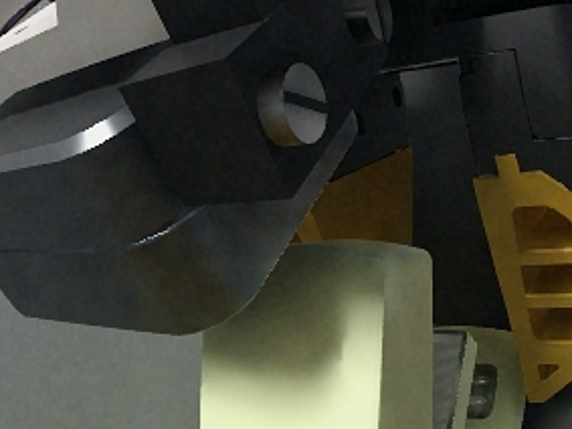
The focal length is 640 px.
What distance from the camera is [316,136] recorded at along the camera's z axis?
0.047 meters

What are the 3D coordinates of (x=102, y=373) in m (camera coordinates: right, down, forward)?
(-0.068, 0.058, 0.222)

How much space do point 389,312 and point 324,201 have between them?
58 mm

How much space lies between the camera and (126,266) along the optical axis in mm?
57

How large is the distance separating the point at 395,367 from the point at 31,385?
0.211 metres

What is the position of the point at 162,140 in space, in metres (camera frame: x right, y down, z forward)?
(-0.010, -0.006, 0.050)

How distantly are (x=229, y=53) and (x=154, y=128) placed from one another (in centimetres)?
1.0

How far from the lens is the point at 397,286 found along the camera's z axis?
0.248 ft

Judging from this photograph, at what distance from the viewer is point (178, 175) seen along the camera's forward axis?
0.052m

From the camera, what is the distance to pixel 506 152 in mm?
98

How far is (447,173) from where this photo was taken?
0.185 meters

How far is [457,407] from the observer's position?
117 millimetres

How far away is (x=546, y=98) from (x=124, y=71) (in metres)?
0.062

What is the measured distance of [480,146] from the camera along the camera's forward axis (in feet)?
0.326

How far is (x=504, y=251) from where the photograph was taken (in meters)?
0.110

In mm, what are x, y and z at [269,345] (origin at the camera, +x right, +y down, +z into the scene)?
(-2, 17, 80)
